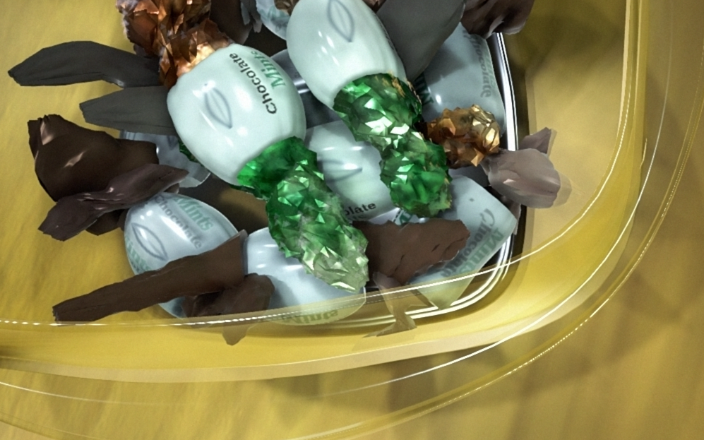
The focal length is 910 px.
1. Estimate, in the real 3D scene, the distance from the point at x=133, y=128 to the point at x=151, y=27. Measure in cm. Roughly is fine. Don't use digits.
two centimetres
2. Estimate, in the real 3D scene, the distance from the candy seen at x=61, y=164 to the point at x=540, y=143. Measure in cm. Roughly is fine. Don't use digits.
eight centimetres
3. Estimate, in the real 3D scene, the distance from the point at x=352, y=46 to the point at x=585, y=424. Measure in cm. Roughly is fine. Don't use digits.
eight centimetres
